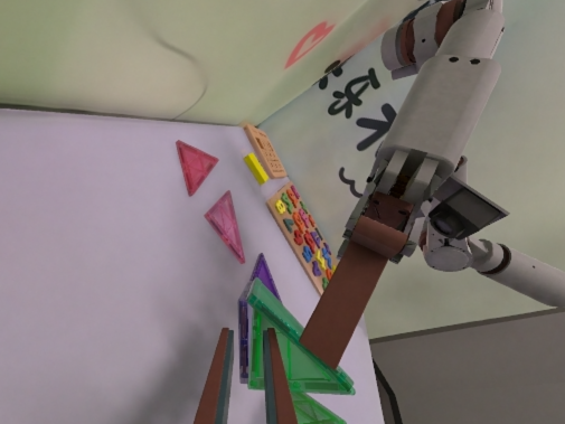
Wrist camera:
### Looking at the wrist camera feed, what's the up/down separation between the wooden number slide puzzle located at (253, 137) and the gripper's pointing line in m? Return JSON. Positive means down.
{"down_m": -0.186}

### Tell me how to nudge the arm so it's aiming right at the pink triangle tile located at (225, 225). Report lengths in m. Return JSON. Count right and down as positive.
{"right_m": -0.029, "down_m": -0.048}

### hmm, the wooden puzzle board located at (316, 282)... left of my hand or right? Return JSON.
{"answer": "right"}

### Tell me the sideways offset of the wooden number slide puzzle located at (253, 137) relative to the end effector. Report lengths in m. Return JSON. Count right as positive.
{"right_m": 0.004}

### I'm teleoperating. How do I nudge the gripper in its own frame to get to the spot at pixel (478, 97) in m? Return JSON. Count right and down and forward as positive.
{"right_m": 0.135, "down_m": -0.151, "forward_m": 0.011}

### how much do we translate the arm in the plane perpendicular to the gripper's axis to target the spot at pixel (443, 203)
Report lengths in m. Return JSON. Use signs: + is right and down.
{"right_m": 0.122, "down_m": -0.088}

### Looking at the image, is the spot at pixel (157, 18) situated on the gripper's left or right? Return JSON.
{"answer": "left"}

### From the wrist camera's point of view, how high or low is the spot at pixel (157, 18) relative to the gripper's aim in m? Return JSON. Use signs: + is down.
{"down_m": -0.208}

